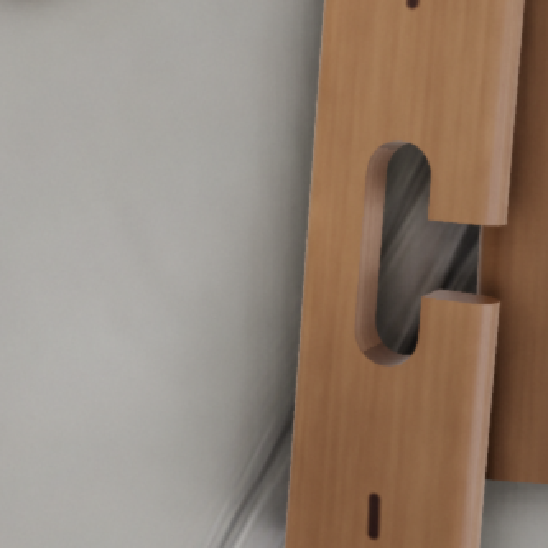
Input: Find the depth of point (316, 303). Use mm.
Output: 138 mm
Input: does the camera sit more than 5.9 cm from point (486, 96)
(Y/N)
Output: Y
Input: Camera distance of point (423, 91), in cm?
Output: 12.8 cm
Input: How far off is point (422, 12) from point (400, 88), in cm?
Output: 1.0 cm
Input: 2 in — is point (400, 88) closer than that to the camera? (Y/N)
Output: N
